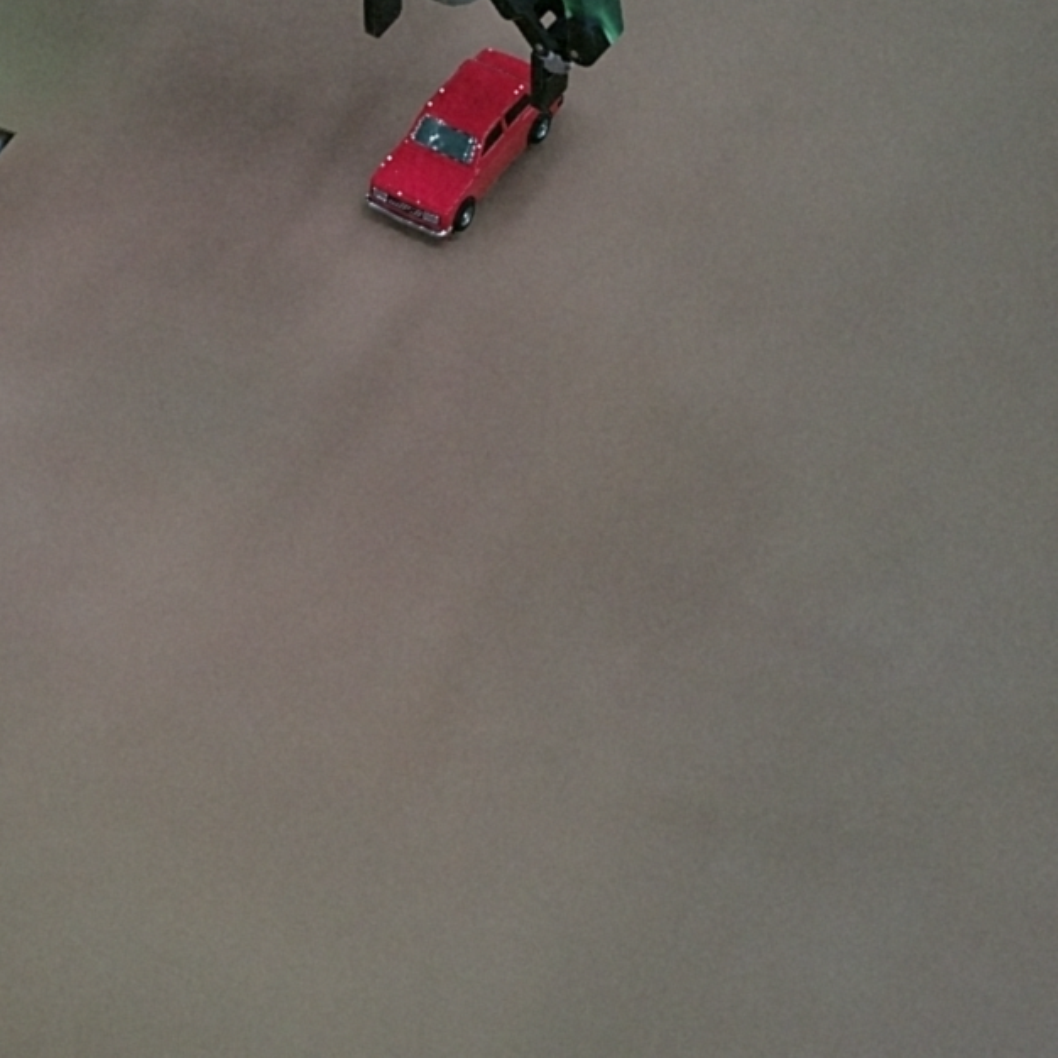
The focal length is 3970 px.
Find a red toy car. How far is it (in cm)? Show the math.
Position in the image: (465, 144)
Opposite edges: (420, 110), (498, 177)
Apparent size = √((498 − 420)² + (177 − 110)²) = 103 px
Physical size ≈ 4.9 cm
Distance = focal length × physical size / apparent size = 3970 × 4.9 / 103 = 188.9 cm
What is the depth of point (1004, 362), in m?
1.789
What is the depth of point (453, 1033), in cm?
157.6
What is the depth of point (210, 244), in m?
1.862
